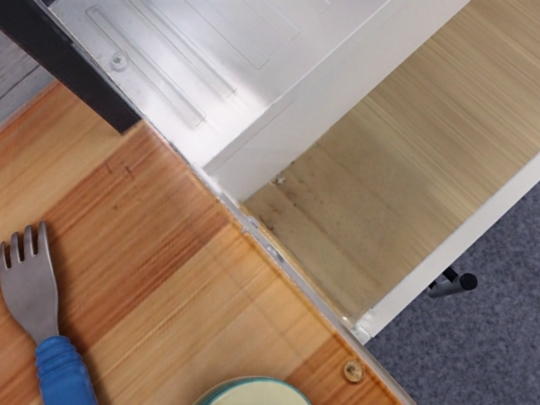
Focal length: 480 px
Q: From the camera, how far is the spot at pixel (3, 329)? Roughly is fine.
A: 0.20 m
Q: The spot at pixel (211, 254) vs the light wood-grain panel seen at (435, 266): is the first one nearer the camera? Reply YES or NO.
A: YES
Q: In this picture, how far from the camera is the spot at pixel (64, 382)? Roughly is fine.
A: 0.19 m
